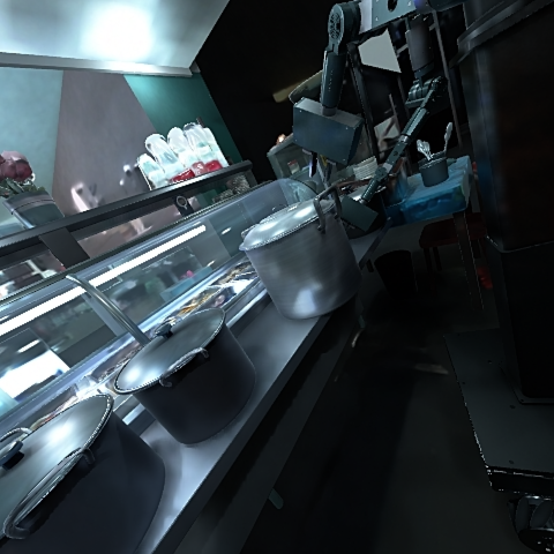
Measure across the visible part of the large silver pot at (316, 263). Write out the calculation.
Real size ≈ 32.3 cm
Edges: (264, 287), (348, 239)
Apparent size = √((348 − 264)² + (287 − 239)²) = 97 px
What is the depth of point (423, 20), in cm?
74.1
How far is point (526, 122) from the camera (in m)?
0.457
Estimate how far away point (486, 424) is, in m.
0.735
